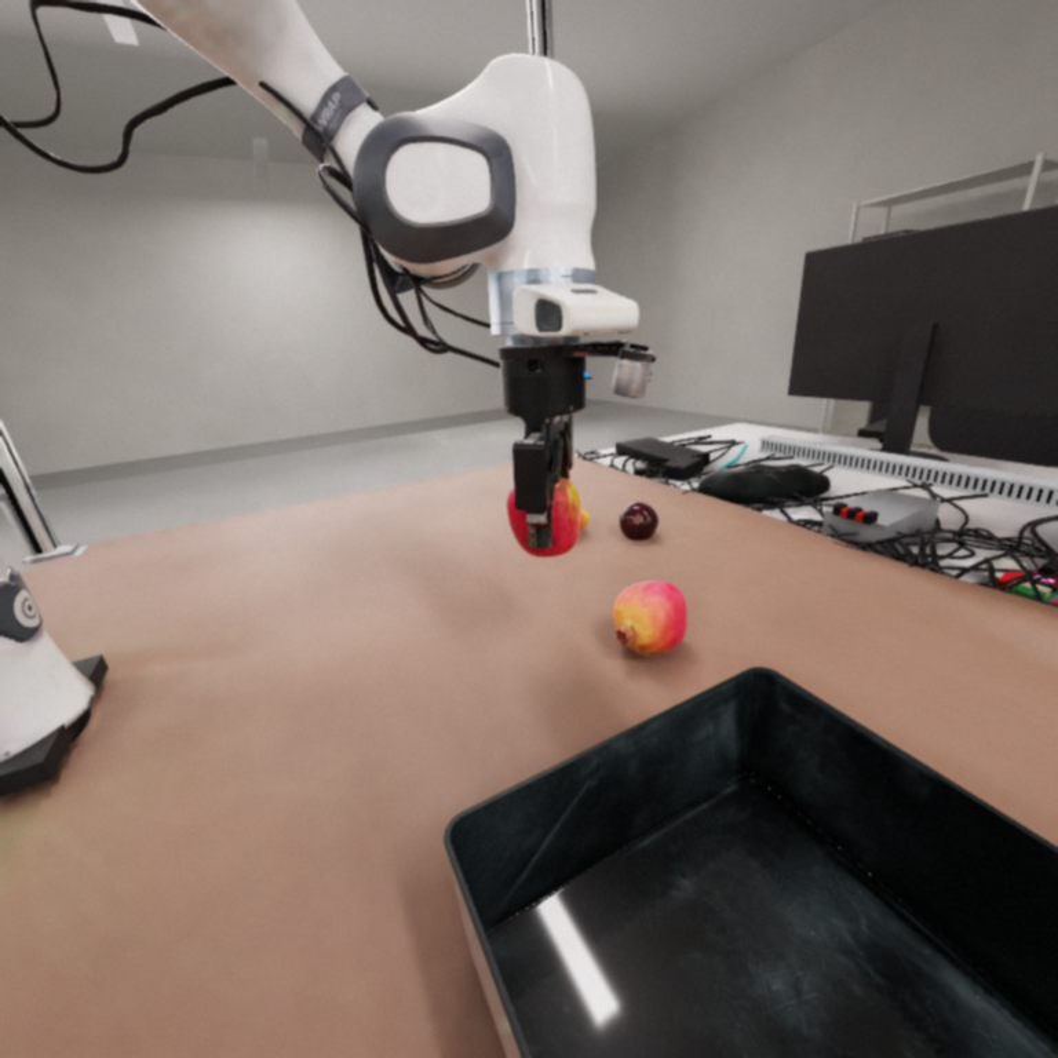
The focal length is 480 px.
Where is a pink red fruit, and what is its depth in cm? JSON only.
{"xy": [656, 628], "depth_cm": 47.9}
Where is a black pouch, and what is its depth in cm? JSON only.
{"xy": [743, 478], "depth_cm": 94.3}
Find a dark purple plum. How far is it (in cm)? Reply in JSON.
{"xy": [642, 528], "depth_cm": 77.5}
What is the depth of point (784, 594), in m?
0.607
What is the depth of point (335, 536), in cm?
90.9
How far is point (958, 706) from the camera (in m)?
0.420
